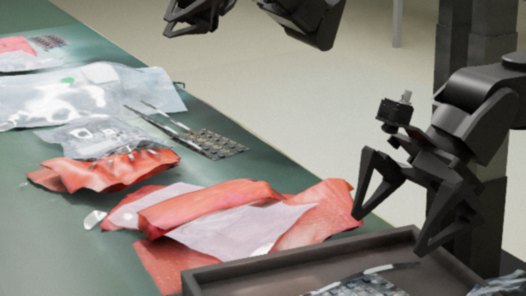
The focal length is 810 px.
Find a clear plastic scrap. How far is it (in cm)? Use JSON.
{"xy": [97, 215], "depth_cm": 108.4}
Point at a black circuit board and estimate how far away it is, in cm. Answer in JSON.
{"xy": [216, 148], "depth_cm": 132.5}
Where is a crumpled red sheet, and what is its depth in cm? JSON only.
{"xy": [131, 171], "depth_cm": 119.1}
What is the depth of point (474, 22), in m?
1.47
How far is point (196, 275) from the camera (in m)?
0.89
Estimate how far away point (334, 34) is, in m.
1.65
